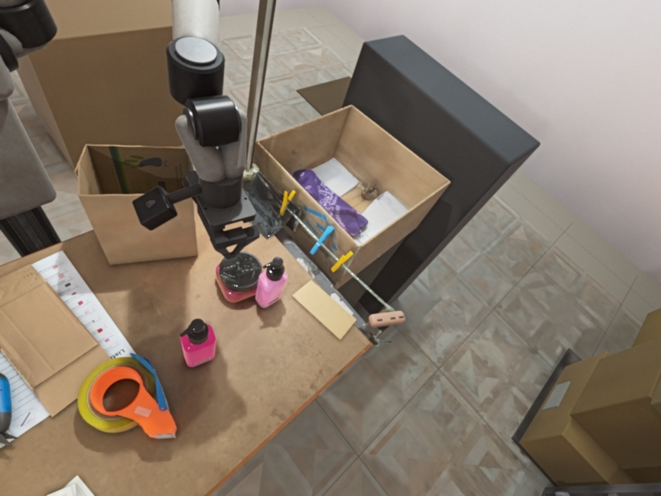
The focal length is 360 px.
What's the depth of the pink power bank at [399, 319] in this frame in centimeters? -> 84.0 cm
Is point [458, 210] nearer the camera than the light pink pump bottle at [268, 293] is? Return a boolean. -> False
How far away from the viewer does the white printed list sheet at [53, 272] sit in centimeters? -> 73.8 cm
